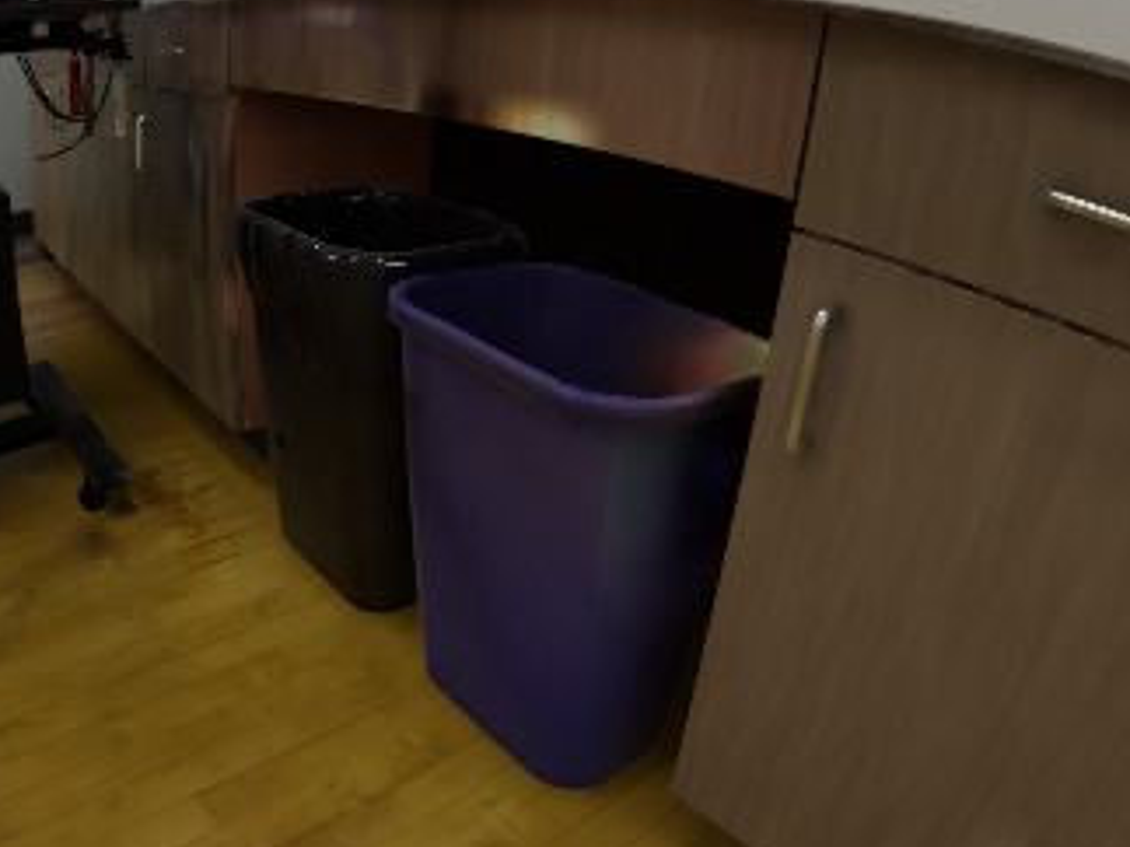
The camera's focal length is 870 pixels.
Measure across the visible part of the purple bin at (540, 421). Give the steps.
True size ≈ 55.7 cm
Opposite edges: (490, 738), (590, 270)
Size in pixels = sqrt((590 - 490)^2 + (738 - 270)^2) = 479 px
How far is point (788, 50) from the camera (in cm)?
52.8
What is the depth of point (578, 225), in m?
1.232
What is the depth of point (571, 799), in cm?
92.3
